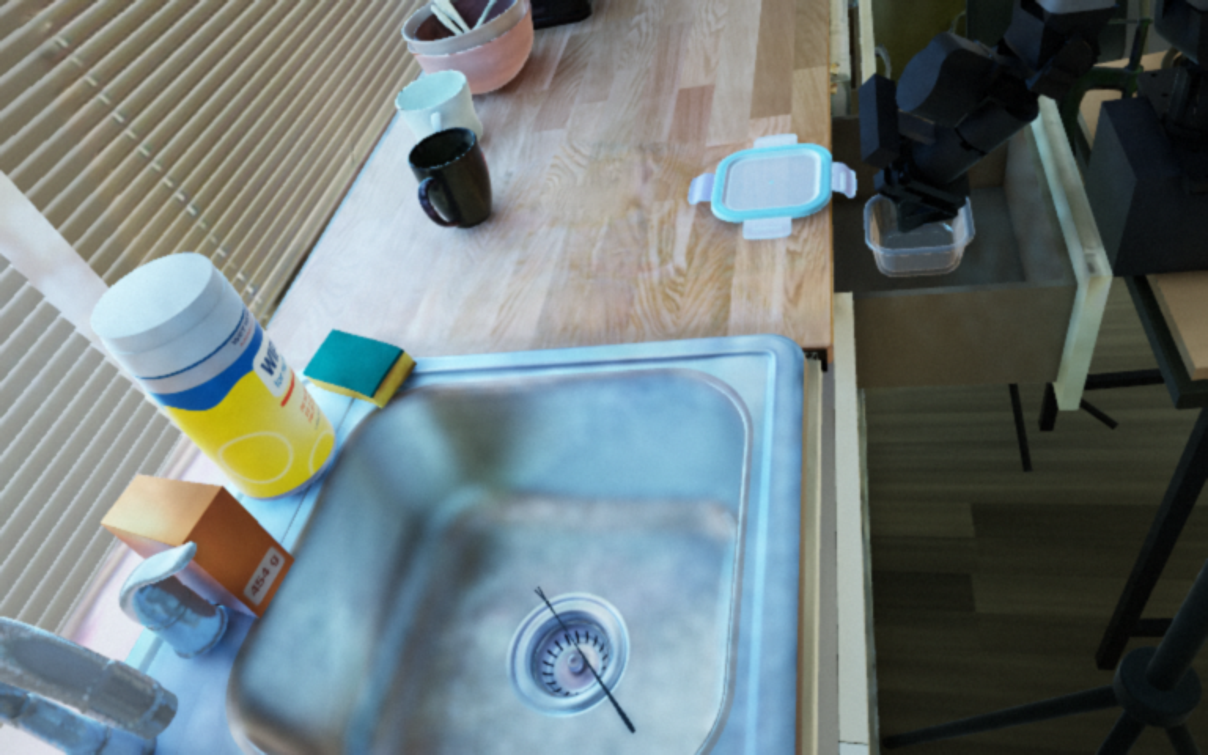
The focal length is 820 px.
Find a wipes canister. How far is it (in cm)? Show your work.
Position in the image: (213, 332)
Endpoints: (128, 273), (318, 476)
Apparent span = √((318 − 128)² + (476 − 273)²) = 278 px
True span ≈ 23.5 cm
Depth = focal length × true span ÷ apparent span = 820 × 23.5 ÷ 278 = 69.3 cm
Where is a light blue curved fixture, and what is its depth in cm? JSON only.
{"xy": [203, 623], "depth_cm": 66.1}
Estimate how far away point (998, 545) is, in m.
1.520
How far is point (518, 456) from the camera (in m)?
0.876
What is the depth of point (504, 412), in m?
0.828
